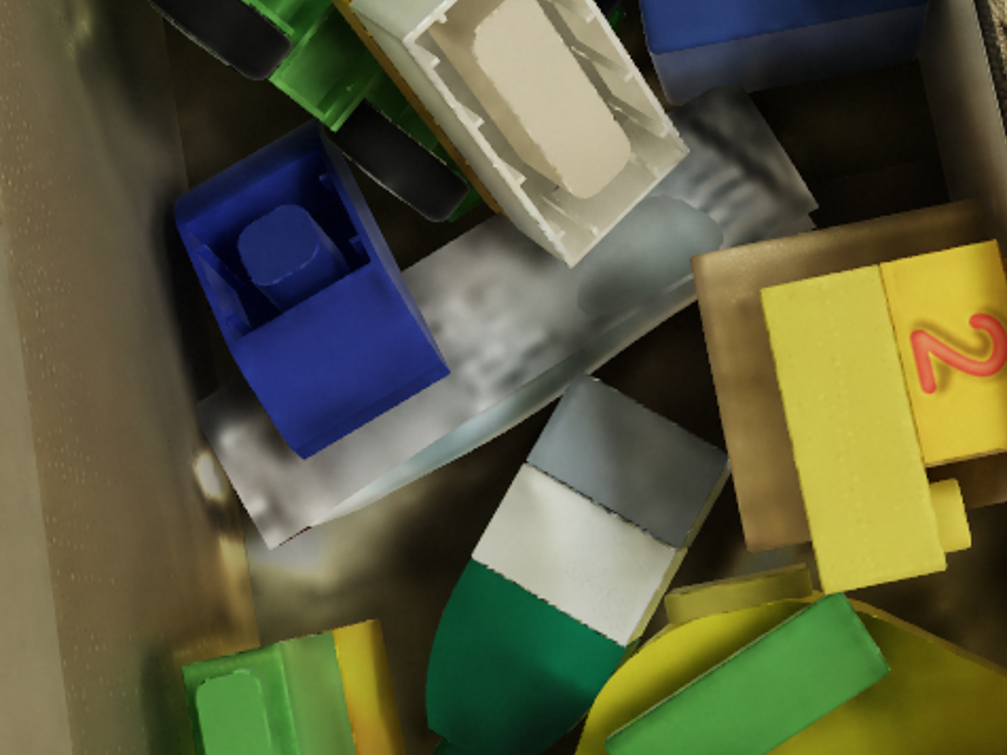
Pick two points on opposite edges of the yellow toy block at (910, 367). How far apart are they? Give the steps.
Real span ~ 4.5 cm
Endpoints: (888, 262), (950, 551)
Span in pixels = sqrt((950 - 888)**2 + (551 - 262)**2) = 296 px
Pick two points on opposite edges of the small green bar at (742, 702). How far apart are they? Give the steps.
Real span ~ 1.6 cm
Endpoints: (717, 664), (772, 748)
Span in pixels = sqrt((772 - 717)**2 + (748 - 664)**2) = 100 px
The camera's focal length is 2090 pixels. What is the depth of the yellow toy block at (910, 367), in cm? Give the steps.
Depth = focal length * real span / span in pixels = 2090 * 4.5 / 296 = 31.8 cm
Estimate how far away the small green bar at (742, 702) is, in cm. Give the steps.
Depth = focal length * real span / span in pixels = 2090 * 1.6 / 100 = 33.4 cm
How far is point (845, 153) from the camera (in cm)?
41.7
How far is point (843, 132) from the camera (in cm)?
41.8
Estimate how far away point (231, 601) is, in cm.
39.3
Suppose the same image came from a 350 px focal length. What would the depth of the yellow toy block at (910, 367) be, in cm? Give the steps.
Depth = focal length * real span / span in pixels = 350 * 4.5 / 296 = 5.3 cm
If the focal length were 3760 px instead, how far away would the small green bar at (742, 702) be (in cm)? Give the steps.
Depth = focal length * real span / span in pixels = 3760 * 1.6 / 100 = 60.2 cm
